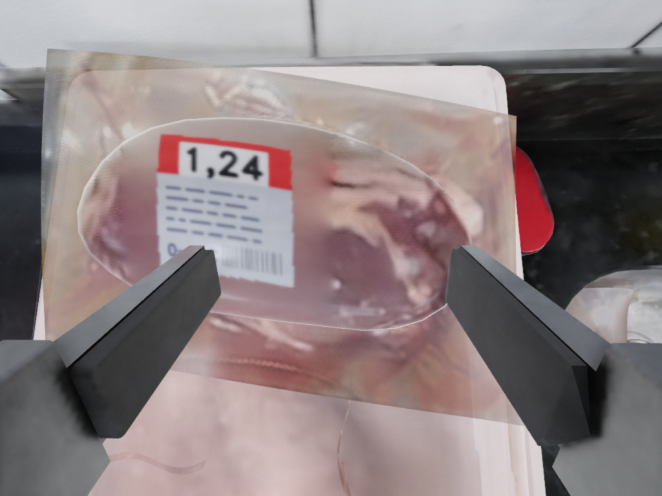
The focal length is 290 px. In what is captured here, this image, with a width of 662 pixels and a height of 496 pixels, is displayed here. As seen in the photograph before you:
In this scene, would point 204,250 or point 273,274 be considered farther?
point 273,274

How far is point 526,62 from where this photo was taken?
21.6 cm

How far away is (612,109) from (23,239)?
59.8cm

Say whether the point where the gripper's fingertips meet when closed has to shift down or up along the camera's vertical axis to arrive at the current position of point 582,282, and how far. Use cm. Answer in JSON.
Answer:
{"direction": "down", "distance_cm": 2.8}

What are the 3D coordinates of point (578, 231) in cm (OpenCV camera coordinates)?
(25.9, -1.7, 29.9)

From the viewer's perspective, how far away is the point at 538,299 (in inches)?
2.07

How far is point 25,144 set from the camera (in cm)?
31.2

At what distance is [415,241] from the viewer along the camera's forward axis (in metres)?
0.154

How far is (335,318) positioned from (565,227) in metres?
0.289

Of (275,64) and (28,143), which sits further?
(28,143)

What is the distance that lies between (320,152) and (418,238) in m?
0.071

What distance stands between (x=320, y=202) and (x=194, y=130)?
0.083 metres

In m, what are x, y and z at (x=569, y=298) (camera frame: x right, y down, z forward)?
(0.240, 0.051, 0.289)

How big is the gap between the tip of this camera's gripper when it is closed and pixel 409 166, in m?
0.108

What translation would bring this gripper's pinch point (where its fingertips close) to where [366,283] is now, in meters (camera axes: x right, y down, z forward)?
(0.018, 0.012, 0.073)

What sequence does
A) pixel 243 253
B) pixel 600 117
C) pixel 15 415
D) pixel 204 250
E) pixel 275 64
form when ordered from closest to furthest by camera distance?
1. pixel 15 415
2. pixel 204 250
3. pixel 243 253
4. pixel 275 64
5. pixel 600 117

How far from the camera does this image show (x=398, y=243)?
15.3 centimetres

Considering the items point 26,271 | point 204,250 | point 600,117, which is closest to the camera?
point 204,250

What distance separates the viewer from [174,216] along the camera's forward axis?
0.153 meters

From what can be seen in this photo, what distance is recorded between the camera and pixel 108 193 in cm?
15.9

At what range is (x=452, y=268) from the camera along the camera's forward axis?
7.5 cm

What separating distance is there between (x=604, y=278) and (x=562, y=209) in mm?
237

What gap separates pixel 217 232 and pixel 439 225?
0.120 meters

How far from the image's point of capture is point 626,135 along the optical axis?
307 millimetres

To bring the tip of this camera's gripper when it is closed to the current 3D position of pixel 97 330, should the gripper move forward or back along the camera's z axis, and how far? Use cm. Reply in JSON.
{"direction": "back", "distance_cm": 3.4}

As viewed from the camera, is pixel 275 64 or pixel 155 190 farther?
pixel 275 64

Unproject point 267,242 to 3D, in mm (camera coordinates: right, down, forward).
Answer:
(-34, -3, 151)
